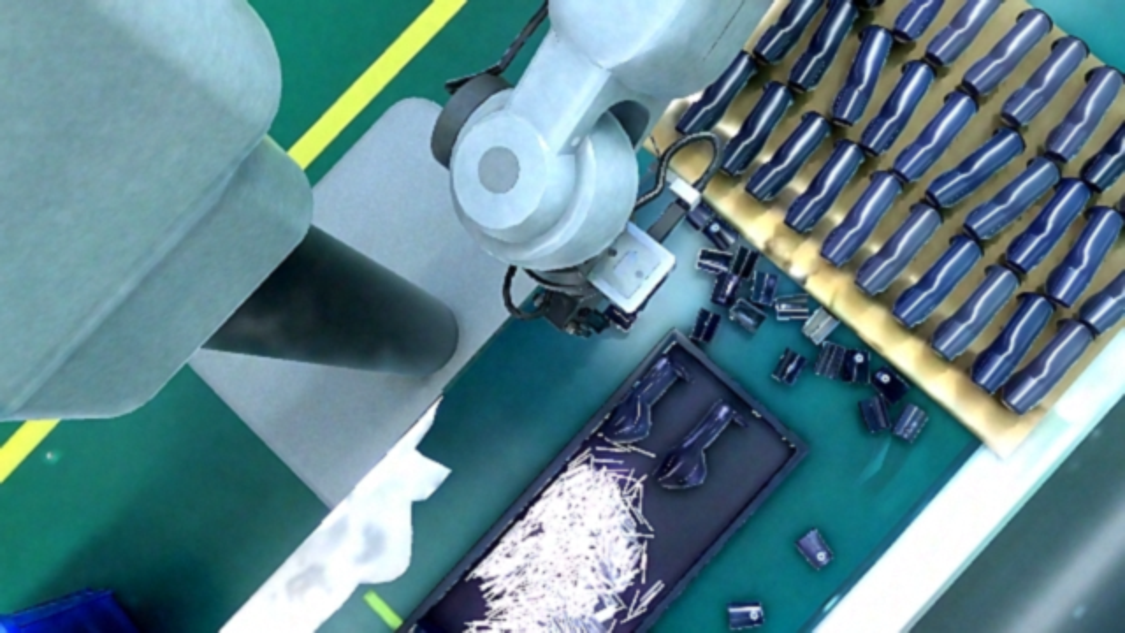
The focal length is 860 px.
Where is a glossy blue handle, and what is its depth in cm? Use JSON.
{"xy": [1099, 78], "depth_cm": 71.7}
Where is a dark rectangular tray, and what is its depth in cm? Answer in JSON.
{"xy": [672, 510], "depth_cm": 73.8}
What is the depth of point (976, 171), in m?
0.71
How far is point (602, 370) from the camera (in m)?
0.76
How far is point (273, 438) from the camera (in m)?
1.32
